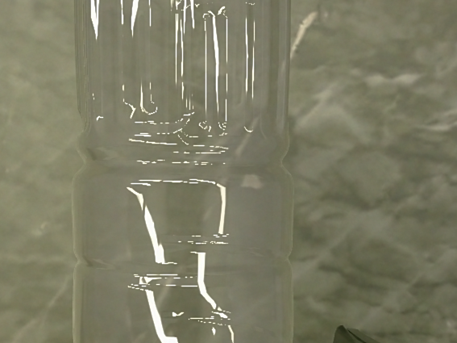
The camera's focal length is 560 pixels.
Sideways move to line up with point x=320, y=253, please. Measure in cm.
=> right: 5.0 centimeters
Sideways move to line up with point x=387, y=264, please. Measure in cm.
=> right: 7.4 centimeters
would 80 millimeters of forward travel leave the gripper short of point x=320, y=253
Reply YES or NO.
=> NO
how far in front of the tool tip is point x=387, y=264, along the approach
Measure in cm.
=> approximately 4.8 centimeters
